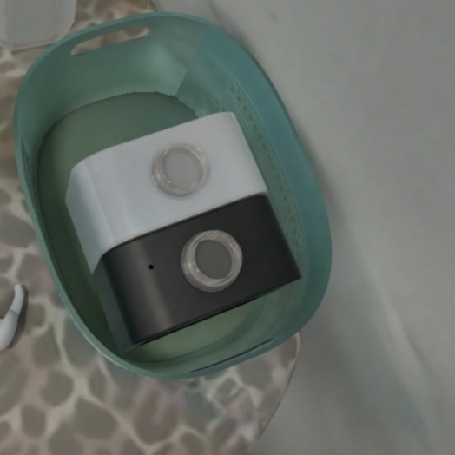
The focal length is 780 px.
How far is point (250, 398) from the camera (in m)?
0.492
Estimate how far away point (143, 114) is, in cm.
54.3
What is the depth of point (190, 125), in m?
0.431
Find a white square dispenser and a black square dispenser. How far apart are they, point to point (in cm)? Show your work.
White square dispenser: pixel (118, 180), depth ~ 41.3 cm
Black square dispenser: pixel (240, 272), depth ~ 40.7 cm
Gap across the image ~ 7.9 cm
Depth gap = 41.3 - 40.7 = 0.6 cm
Total distance = sqrt(gap across the image**2 + depth gap**2) = sqrt(7.9**2 + 0.6**2) = 7.9 cm
